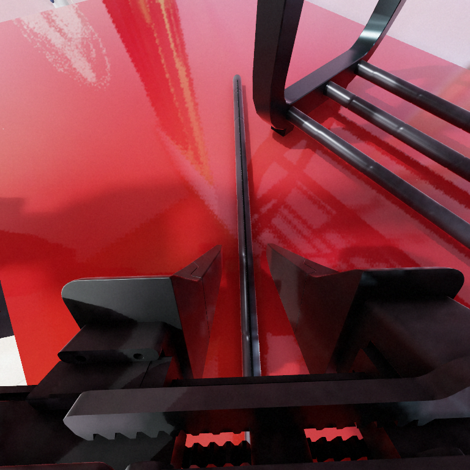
Shift the hand to face the black metal rack located at [274, 96]: how much over and up or down in millimetres? Answer: right by 24mm, up by 108mm
What is the two-direction offset between the gripper axis and the surface at [284, 37] in millimetres? Answer: right by 22mm, up by 127mm
Are my finger tips less than 300mm off from the surface at [443, 145]? Return a boolean. Answer: true
